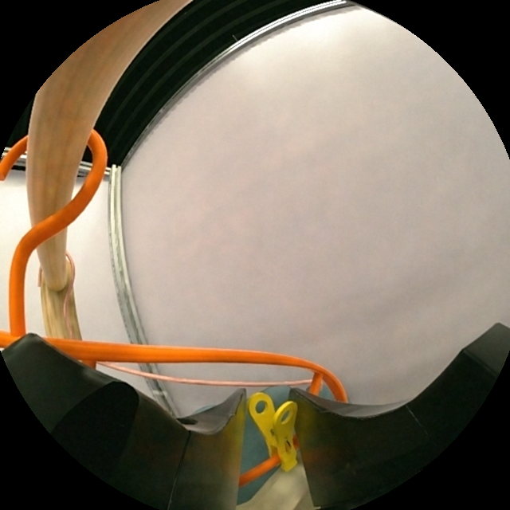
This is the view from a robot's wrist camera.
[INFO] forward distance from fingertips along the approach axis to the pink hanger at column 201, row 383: 0.018 meters
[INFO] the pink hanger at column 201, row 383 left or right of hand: Left
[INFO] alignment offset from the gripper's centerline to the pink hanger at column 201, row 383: 0.050 meters left, then 0.024 meters down
